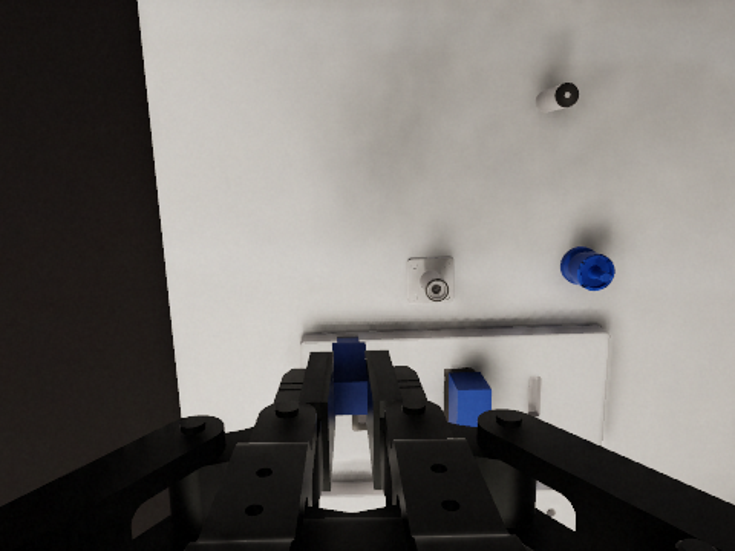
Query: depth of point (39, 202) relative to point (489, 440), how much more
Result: Looks like 0.098 m.
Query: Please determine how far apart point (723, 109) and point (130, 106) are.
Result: Straight line: 0.215 m.
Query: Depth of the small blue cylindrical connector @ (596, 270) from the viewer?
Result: Roughly 0.190 m from the viewpoint.
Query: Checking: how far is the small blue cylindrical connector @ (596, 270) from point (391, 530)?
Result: approx 0.143 m
